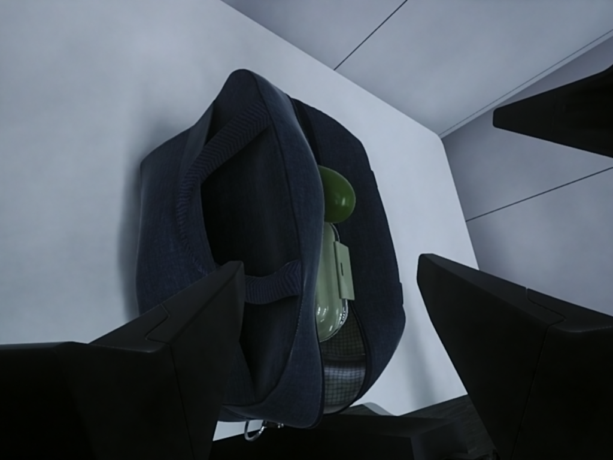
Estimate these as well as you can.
Seen from the camera, the green cucumber at 339,199 lies at a depth of 9.7 in.
The depth of point 252,456 is 28.6 in.
Looking through the camera, point 148,314 is about 2.8 in away.
Depth-wise, point 454,156 exceeds point 374,248 by 23.8 in.
